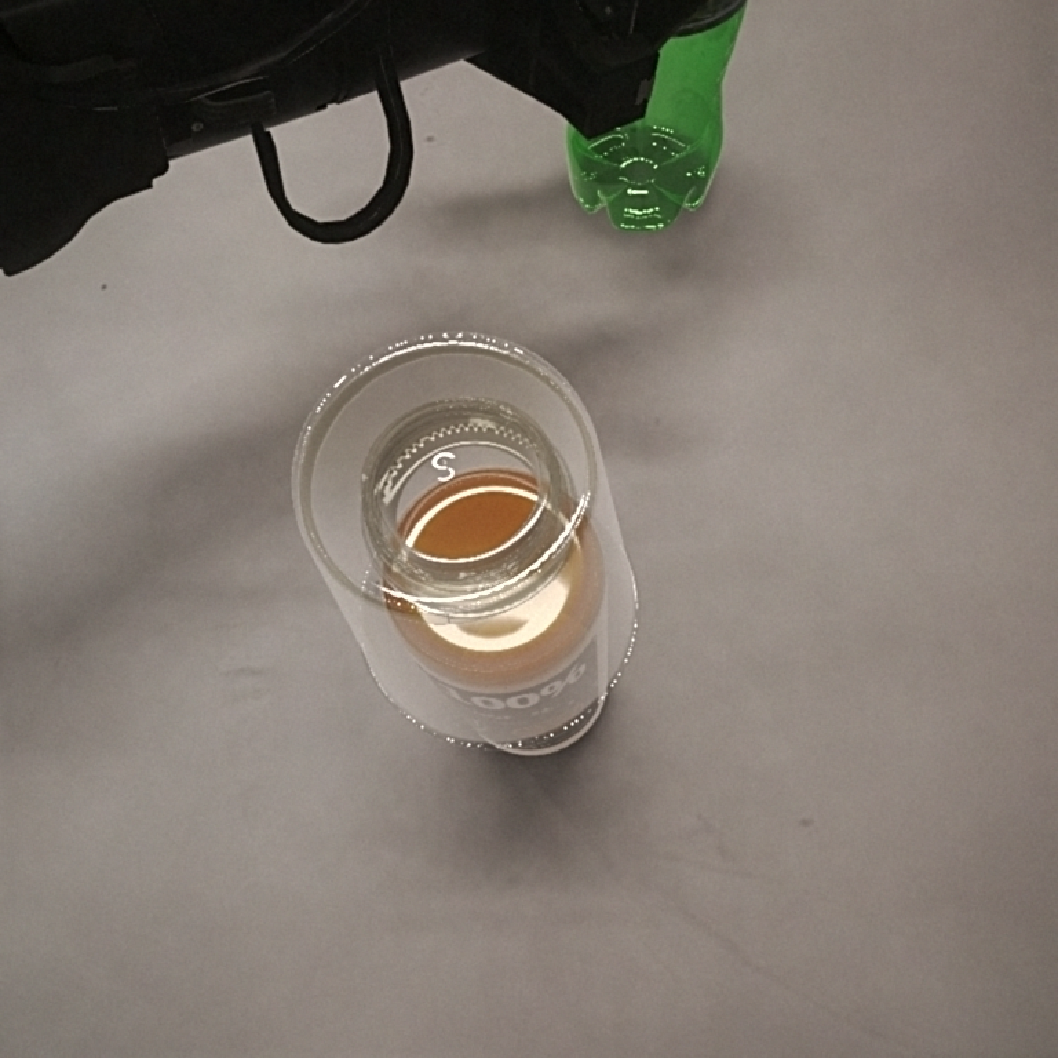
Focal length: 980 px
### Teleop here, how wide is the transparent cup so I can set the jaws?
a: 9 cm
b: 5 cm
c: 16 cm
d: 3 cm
b: 5 cm

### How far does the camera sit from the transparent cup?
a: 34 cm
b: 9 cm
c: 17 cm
c: 17 cm

